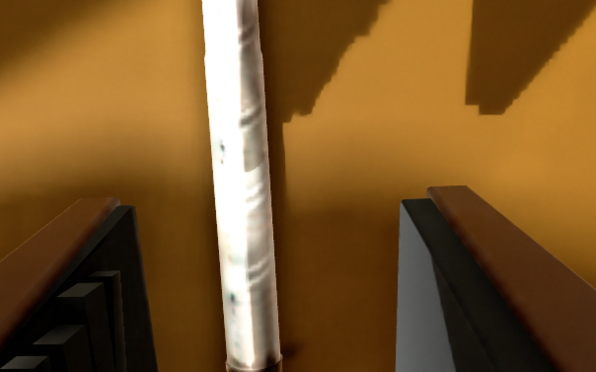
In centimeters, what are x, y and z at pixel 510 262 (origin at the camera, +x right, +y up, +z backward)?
(1.6, -0.6, -4.5)

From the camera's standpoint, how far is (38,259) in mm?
48

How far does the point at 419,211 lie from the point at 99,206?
32 millimetres

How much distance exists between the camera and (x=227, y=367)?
106mm

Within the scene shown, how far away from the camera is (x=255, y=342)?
103mm

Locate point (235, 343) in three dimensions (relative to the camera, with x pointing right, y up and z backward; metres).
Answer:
(-0.011, -0.028, -0.104)

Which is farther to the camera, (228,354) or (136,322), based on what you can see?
(228,354)

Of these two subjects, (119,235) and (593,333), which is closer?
(593,333)

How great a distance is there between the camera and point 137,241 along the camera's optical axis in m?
0.061

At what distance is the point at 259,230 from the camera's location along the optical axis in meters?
0.101

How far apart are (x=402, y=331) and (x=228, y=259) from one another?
45 millimetres

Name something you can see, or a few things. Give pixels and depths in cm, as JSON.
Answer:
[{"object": "white pen", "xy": [231, 174], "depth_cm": 9.9}]

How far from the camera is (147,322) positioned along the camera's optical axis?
64mm

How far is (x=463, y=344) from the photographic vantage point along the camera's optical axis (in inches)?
1.58

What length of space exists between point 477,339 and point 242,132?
67mm

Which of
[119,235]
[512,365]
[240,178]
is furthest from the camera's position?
[240,178]

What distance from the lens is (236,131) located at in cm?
9.8

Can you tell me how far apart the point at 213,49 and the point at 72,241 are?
0.054 metres
